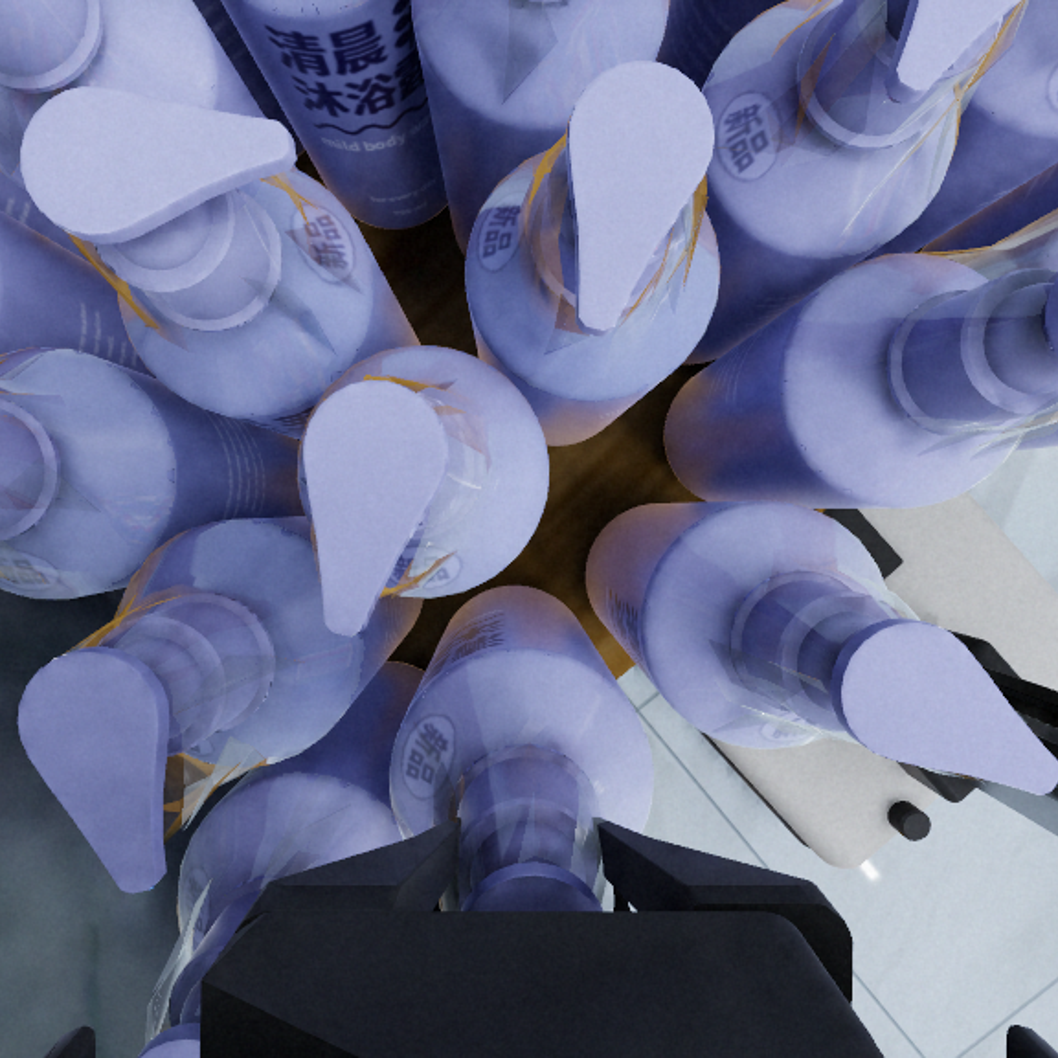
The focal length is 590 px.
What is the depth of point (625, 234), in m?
0.120
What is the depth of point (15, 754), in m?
0.191
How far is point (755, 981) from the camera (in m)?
0.063
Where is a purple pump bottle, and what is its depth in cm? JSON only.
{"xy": [410, 518], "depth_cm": 12.1}
